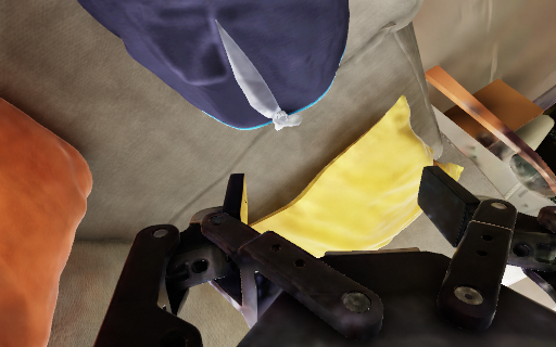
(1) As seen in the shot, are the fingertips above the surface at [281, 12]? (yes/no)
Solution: No
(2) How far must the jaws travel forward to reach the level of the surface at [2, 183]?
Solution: About 4.7 centimetres
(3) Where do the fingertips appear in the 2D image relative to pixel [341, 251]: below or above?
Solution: Above
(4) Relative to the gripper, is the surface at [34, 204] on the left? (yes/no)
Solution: Yes
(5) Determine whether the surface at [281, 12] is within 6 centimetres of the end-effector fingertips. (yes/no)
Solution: No
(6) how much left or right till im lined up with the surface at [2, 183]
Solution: 20.6 centimetres left
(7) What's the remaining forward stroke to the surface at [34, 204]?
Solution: About 5.9 centimetres
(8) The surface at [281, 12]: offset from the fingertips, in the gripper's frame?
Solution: 2.1 centimetres left, 7.8 centimetres up, 7.9 centimetres forward
